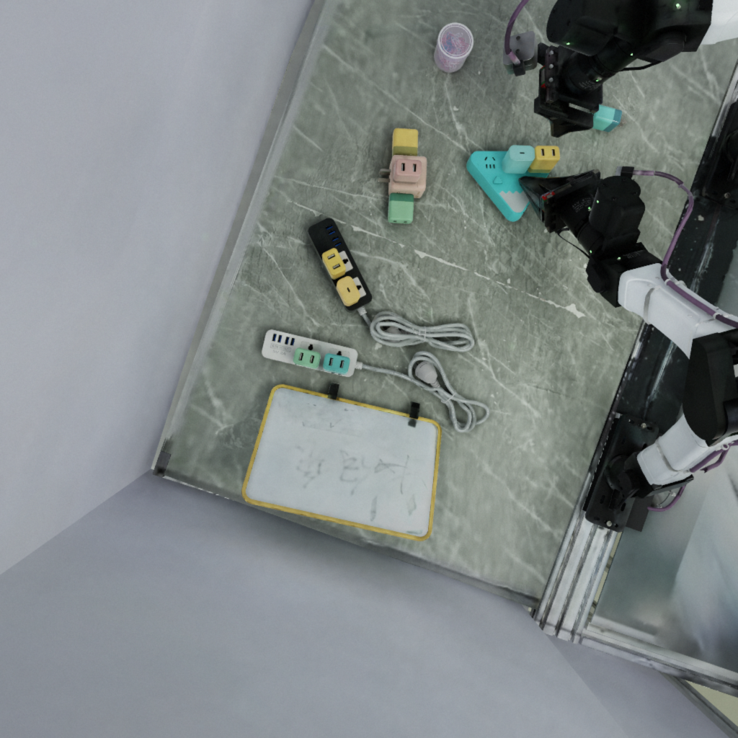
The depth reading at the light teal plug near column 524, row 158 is 38.3 inches.
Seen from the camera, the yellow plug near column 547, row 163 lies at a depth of 38.7 inches.
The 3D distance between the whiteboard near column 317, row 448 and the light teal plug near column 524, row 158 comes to 22.9 inches.
